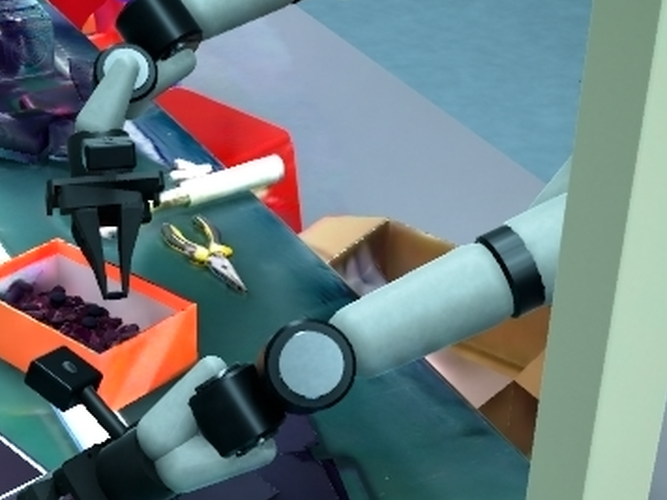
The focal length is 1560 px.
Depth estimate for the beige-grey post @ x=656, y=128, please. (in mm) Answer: about 550 millimetres
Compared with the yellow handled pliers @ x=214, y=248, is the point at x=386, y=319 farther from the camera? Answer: no
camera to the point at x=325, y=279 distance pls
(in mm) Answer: about 1550 millimetres
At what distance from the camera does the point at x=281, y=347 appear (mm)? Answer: about 1059 millimetres
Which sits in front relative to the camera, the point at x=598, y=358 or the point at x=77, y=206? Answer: the point at x=598, y=358
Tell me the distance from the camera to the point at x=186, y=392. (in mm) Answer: about 1090 millimetres
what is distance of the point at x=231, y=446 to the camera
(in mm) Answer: about 1077 millimetres
